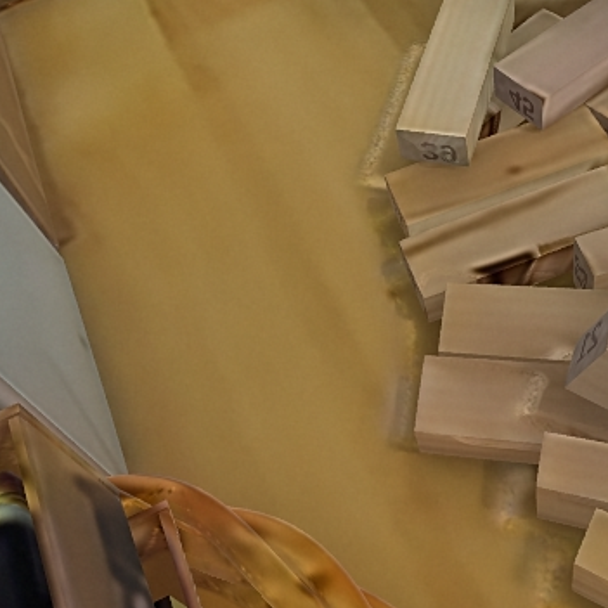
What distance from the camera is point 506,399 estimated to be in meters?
0.222

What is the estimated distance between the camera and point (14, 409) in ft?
0.438

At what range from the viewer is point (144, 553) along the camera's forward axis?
172 mm

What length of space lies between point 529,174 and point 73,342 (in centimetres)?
14.1

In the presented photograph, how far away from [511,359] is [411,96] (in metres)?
0.087

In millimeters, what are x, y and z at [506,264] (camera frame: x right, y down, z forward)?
(56, -11, 243)

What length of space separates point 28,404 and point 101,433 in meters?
0.046

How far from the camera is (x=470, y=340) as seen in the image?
23.2cm

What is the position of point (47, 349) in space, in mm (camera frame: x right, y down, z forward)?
(-65, 11, 230)

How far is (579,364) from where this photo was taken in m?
0.200

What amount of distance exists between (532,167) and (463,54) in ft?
0.138

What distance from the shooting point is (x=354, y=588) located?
162 mm

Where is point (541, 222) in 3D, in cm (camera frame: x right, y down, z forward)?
(6.7, -2.3, 24.7)

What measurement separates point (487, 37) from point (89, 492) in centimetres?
18.9

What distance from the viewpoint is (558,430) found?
0.705 ft

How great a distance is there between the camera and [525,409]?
219 millimetres

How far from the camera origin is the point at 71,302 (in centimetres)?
28.0
